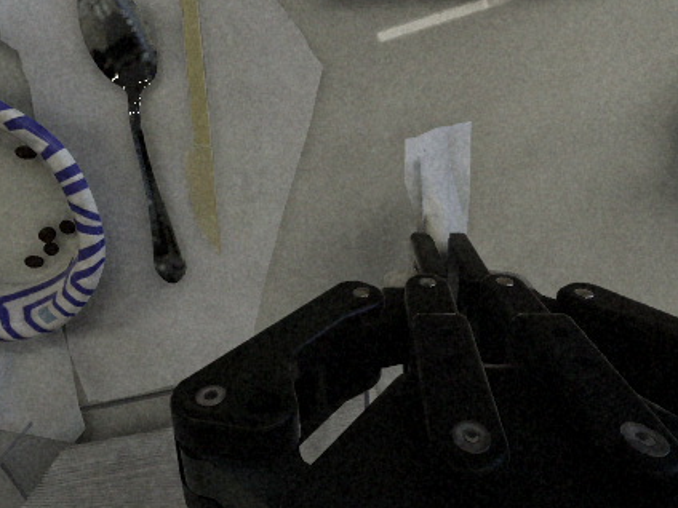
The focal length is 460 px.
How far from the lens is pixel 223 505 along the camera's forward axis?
8.4 cm

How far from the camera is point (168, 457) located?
1.023ft

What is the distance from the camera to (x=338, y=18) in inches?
9.21

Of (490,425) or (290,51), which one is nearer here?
(490,425)

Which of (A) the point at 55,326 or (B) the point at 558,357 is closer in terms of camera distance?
(B) the point at 558,357

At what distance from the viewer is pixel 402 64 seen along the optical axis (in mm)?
242

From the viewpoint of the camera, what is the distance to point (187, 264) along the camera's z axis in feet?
0.963

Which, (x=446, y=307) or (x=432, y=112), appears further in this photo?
(x=432, y=112)

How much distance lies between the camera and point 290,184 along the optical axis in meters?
0.269

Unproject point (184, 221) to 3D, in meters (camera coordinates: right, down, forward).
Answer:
(-0.094, -0.020, 0.281)

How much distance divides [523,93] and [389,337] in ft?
0.622

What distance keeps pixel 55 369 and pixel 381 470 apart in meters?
0.333

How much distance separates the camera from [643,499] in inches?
2.59

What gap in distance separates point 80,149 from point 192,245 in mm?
83

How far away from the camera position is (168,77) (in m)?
0.247

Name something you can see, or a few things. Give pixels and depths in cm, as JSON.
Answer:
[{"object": "plastic knife", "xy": [199, 104], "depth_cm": 25.0}, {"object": "napkin", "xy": [442, 171], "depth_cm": 18.0}]

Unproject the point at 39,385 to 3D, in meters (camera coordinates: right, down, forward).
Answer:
(-0.214, 0.094, 0.333)

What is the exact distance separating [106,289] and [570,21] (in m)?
0.315
